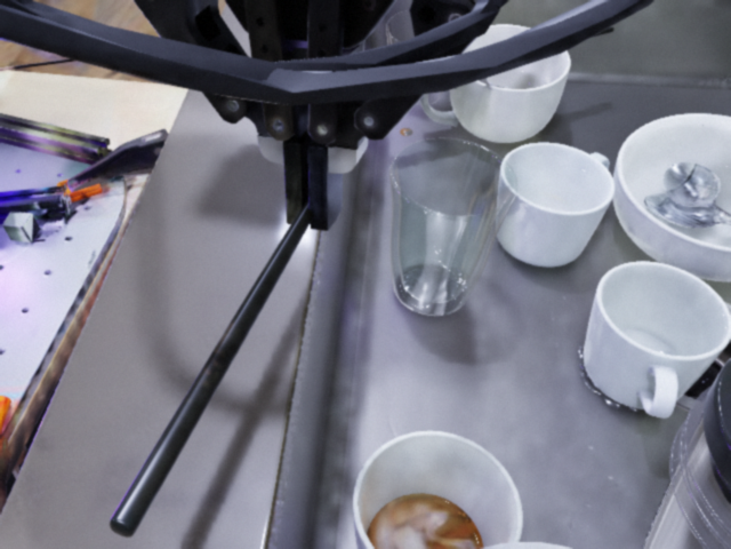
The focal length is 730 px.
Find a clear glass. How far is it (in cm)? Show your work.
Location: (473, 203)
Edge pixels: (453, 138), (453, 312)
Apparent size = 312 - 138 = 174 px
True size ≈ 12.9 cm
Distance from the camera = focal length · true size / apparent size = 730 · 12.9 / 174 = 54.1 cm
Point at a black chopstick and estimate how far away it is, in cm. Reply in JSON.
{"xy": [183, 422], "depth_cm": 21.5}
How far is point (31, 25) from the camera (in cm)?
10.4
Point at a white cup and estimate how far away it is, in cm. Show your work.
Location: (571, 207)
Edge pixels: (550, 266), (562, 144)
Apparent size = √((562 - 550)² + (266 - 144)²) = 123 px
True size ≈ 10.4 cm
Distance from the camera = focal length · true size / apparent size = 730 · 10.4 / 123 = 61.7 cm
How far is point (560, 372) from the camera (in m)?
0.54
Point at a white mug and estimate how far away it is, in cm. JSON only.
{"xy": [659, 356], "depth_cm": 46.0}
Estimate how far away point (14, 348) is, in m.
0.53
